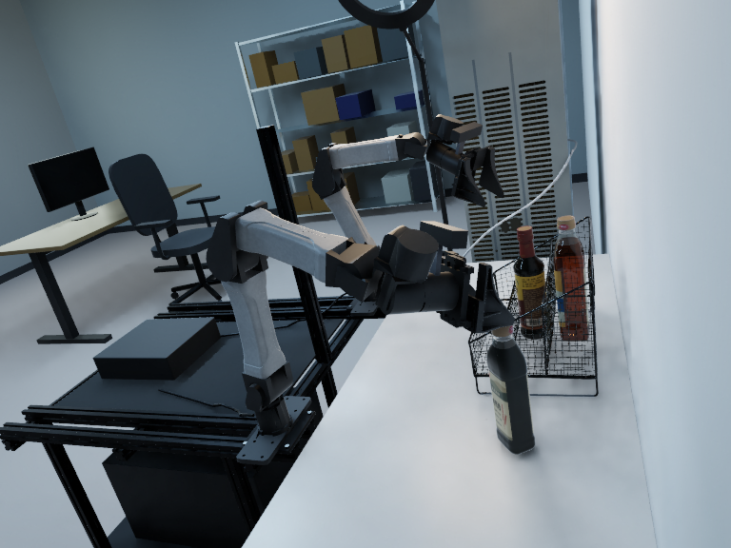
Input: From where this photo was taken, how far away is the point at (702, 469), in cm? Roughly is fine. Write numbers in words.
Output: Thirty-nine centimetres
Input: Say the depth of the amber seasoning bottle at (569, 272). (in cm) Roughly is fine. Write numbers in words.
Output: One hundred ten centimetres
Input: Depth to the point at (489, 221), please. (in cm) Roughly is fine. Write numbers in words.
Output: One hundred eighty-nine centimetres
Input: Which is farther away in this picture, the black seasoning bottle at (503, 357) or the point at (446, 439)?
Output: The point at (446, 439)
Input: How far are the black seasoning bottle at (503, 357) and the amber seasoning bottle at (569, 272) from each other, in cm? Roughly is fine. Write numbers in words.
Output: Thirty-two centimetres
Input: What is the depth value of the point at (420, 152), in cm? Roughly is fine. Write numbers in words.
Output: One hundred thirty-nine centimetres
